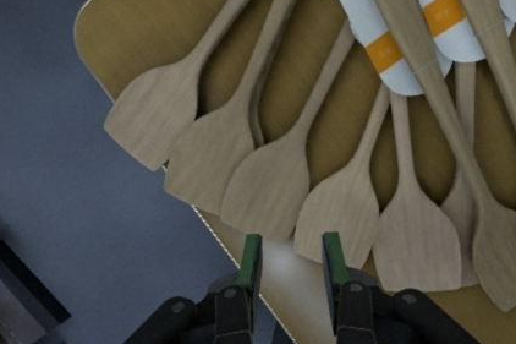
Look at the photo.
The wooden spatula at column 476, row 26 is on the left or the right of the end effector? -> right
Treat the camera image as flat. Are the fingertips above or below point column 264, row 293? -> above
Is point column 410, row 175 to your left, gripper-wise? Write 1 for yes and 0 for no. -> 0
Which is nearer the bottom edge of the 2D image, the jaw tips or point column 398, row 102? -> the jaw tips
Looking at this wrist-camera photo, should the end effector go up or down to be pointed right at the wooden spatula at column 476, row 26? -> up
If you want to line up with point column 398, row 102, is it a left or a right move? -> right
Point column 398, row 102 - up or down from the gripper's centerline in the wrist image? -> up
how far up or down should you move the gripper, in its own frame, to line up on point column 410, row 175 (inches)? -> down: 0.5 inches
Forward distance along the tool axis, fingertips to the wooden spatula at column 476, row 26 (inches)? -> 5.7 inches
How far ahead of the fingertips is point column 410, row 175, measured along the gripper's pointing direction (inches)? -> 5.2 inches
